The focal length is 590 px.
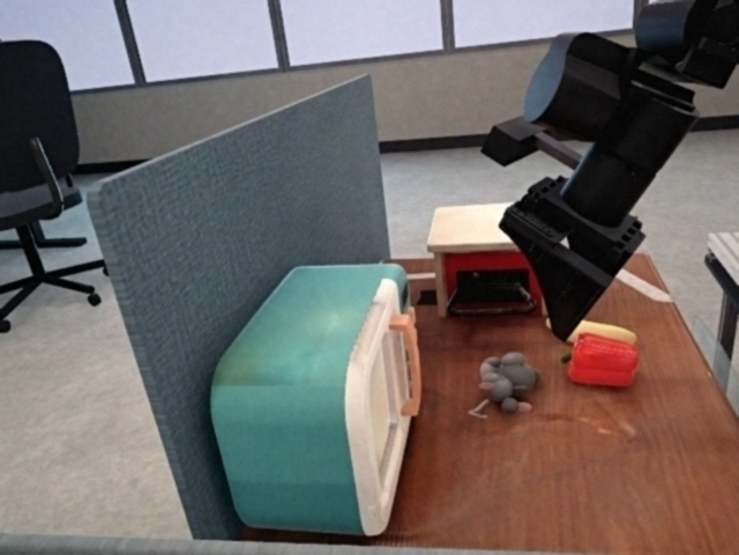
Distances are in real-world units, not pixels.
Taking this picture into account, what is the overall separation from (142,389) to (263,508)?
1.687 m

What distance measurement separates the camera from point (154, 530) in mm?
1367

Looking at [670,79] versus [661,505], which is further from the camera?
[670,79]

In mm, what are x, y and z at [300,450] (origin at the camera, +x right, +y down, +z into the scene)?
(-45, 114, 385)

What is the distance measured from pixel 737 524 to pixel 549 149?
31.3 cm

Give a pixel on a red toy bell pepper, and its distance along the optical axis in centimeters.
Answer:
(614, 360), 55.5 centimeters

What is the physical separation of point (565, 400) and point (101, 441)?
154.5 centimetres

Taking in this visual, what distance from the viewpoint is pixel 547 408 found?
55.2 cm

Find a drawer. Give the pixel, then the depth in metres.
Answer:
(477, 278), 0.704 metres

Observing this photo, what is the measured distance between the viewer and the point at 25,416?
1872 mm

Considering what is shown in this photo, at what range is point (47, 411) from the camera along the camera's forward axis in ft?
6.193

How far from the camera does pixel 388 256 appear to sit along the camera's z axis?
40.09 inches

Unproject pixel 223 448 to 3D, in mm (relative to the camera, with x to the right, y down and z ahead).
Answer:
(-99, 116, 398)

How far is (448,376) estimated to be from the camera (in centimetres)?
62.0

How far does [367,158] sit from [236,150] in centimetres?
43.8

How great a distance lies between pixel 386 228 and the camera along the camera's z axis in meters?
1.004

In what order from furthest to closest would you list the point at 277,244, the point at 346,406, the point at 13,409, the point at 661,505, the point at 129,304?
the point at 13,409
the point at 277,244
the point at 661,505
the point at 346,406
the point at 129,304

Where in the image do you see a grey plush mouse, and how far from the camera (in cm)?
(493,385), 53.8 cm

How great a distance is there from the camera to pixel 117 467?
1589 mm
